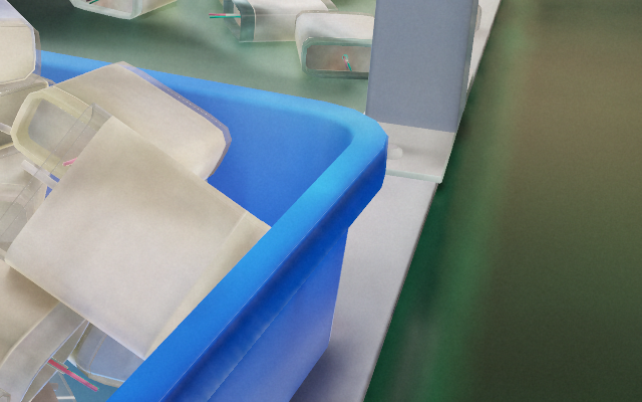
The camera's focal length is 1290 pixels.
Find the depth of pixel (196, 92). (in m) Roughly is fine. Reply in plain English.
Pixel (196, 92) sits about 0.38 m away.
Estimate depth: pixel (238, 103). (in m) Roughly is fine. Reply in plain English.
It's 0.38 m away.
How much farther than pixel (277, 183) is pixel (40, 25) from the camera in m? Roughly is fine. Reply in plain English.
Close to 0.26 m.
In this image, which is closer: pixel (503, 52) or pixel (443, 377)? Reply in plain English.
It's pixel (443, 377).
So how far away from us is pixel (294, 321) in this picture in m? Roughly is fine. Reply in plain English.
I'd estimate 0.33 m.
